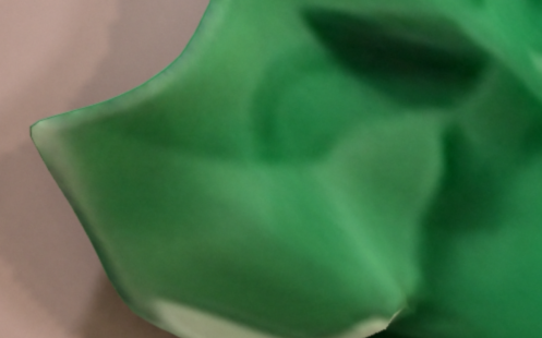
[request] Out of point (x=377, y=38) and point (x=124, y=10), which one is the farther away? Format: JSON
[reply] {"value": "point (x=124, y=10)"}
[request] Point (x=365, y=37) — depth? Give it in centimeters. Format: JSON
[reply] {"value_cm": 36.2}
[request] Camera-to-point (x=472, y=101) range? Give it in centimeters. Format: JSON
[reply] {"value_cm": 34.8}
[request] What's the depth of point (x=381, y=44) in this frame? Give it in centimeters. Format: JSON
[reply] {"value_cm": 36.0}
[request] I'm wondering how far point (x=124, y=10) is from point (x=430, y=284). Give it in centimeters. Format: JSON
[reply] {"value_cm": 17.1}
[request] What is the distance between the camera and point (x=473, y=107)? Give it in centimeters. Format: JSON
[reply] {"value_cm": 34.8}
